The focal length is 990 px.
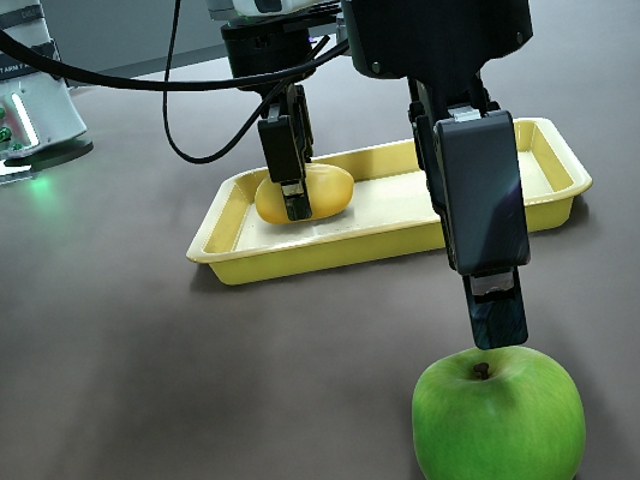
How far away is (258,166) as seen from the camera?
1178mm

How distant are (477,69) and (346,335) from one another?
13.33 inches

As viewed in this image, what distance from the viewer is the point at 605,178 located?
879 millimetres

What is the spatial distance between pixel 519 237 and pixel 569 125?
732 millimetres

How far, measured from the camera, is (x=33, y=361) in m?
0.77

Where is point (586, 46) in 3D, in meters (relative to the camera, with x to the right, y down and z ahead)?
(0.380, -0.276, 1.416)

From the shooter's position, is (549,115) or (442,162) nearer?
(442,162)

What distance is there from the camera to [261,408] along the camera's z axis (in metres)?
0.62

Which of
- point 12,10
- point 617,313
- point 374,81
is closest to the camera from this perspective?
point 617,313

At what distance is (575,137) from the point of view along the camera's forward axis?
101.3cm

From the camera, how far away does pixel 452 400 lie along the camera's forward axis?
44.7cm

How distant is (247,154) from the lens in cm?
124.6

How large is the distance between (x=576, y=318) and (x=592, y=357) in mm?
54

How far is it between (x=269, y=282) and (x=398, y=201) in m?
0.18

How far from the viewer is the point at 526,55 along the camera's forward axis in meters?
1.44

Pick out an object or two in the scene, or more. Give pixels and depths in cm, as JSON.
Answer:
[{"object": "yellow potato", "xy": [332, 180], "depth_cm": 89.7}]

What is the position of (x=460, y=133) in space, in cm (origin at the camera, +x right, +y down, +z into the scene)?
(5.0, -3.8, 35.6)

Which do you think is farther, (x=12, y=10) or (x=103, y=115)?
(x=103, y=115)
